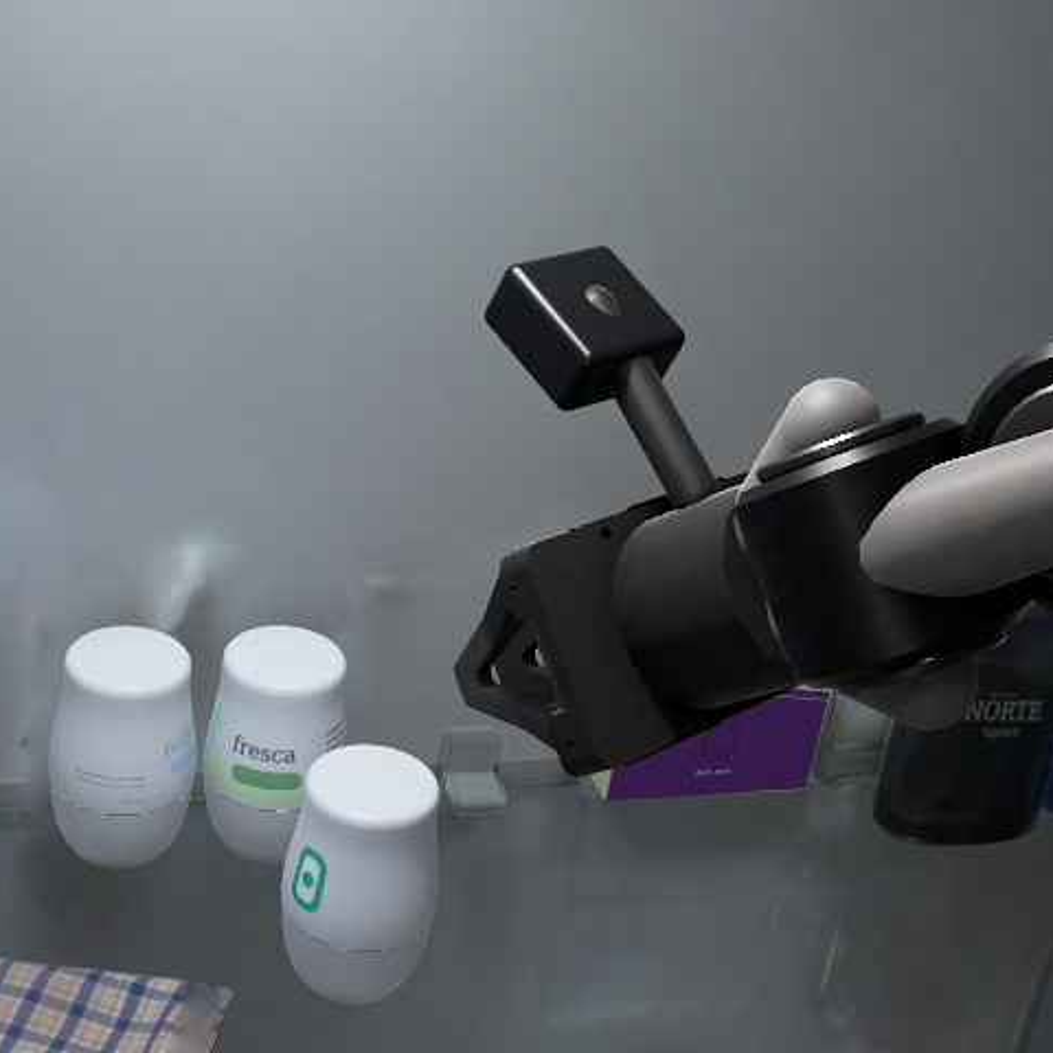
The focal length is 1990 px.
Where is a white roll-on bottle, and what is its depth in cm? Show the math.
Location: (257, 714)
Edge pixels: (260, 809), (300, 627)
Size in pixels = sqrt((300 - 260)^2 + (809 - 627)^2) = 186 px
Real size ≈ 7.0 cm
Distance = focal length * real size / size in pixels = 1990 * 7.0 / 186 = 74.9 cm
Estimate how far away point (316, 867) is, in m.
0.67
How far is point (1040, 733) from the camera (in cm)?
81.0
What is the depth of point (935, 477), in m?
0.44
